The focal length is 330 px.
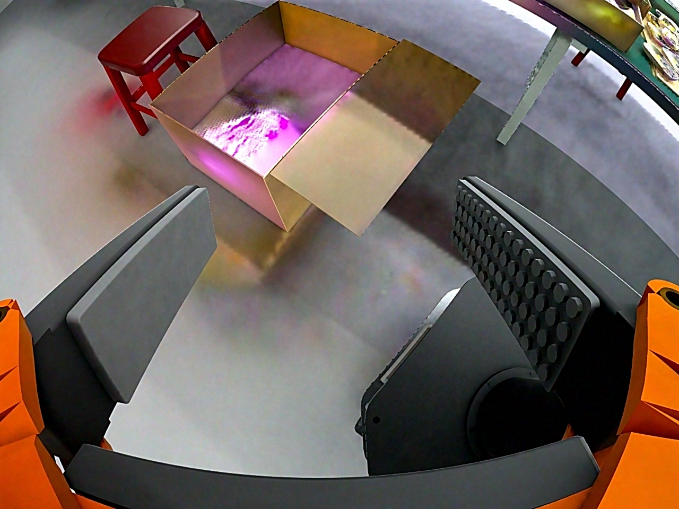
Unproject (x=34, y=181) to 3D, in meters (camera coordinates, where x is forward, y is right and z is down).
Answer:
(1.141, -1.513, -0.362)

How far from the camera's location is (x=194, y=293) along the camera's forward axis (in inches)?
38.63

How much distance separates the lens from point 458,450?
492 mm

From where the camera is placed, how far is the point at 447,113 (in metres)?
0.758

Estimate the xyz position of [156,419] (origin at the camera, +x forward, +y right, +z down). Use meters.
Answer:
(0.863, -0.582, 0.526)

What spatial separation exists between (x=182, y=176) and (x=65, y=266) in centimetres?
61.8

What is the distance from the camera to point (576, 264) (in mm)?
46

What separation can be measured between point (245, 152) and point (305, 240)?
0.329 m

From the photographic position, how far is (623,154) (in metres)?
1.132

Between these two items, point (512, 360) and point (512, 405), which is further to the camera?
point (512, 360)

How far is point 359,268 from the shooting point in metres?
0.998

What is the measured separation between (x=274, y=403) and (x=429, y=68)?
3.408 feet

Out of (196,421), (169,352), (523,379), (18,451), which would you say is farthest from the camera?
(169,352)

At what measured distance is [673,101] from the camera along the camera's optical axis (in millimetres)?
305

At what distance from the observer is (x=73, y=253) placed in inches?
40.48

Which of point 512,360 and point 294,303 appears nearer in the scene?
point 512,360

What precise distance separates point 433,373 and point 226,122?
3.205ft
